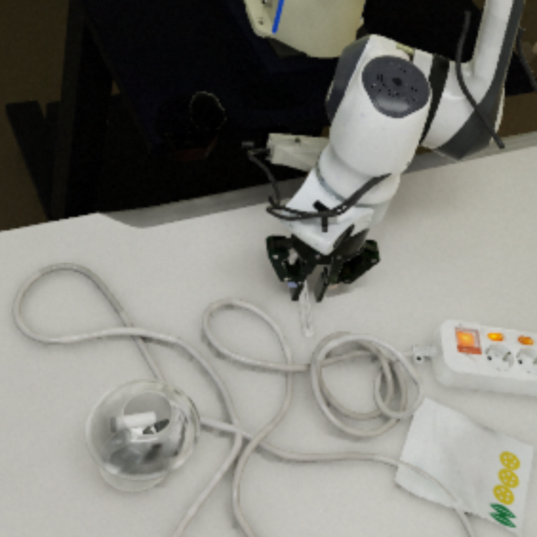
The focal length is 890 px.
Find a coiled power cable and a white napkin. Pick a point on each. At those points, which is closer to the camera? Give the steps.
Coiled power cable: pixel (181, 528), depth ≈ 81.5 cm
White napkin: pixel (457, 457), depth ≈ 99.8 cm
Depths: 81.5 < 99.8
Closer: coiled power cable
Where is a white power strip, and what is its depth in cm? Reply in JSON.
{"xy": [509, 366], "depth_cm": 108.5}
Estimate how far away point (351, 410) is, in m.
1.001
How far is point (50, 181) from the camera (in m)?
1.844
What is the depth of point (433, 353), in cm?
106.5
